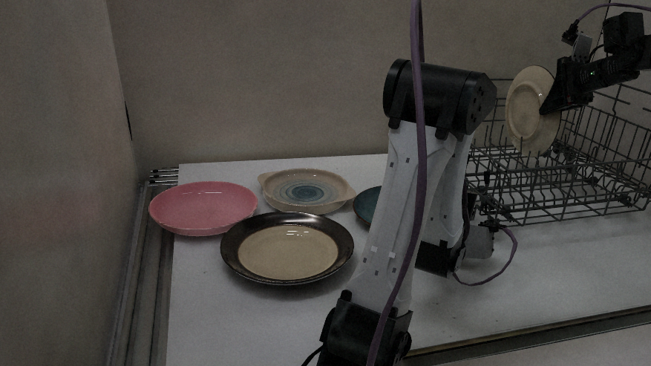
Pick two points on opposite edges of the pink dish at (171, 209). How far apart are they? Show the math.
Real span: about 19.7 cm
Opposite edges: (148, 208), (256, 208)
Span in pixels = 256 - 148 = 108 px
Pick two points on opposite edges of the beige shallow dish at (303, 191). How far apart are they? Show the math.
Real span: about 20.3 cm
Opposite edges: (261, 187), (356, 194)
Span in pixels = sqrt((356 - 261)^2 + (194 - 187)^2) = 95 px
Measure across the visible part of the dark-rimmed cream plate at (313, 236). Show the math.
Real span: about 22.3 cm
Opposite edges: (219, 248), (353, 248)
Span in pixels = 353 - 219 = 134 px
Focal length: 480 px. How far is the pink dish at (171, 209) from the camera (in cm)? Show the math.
Distance = focal length * real span / span in pixels = 480 * 19.7 / 108 = 87.6 cm
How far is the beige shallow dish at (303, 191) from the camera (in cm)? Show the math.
Distance = focal length * real span / span in pixels = 480 * 20.3 / 95 = 102.6 cm
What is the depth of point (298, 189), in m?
1.053
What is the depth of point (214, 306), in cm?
71.9
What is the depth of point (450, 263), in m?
0.651
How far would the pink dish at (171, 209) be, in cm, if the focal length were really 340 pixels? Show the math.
Distance = focal length * real span / span in pixels = 340 * 19.7 / 108 = 62.0 cm
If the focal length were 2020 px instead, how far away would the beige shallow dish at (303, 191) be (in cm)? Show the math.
Distance = focal length * real span / span in pixels = 2020 * 20.3 / 95 = 431.6 cm
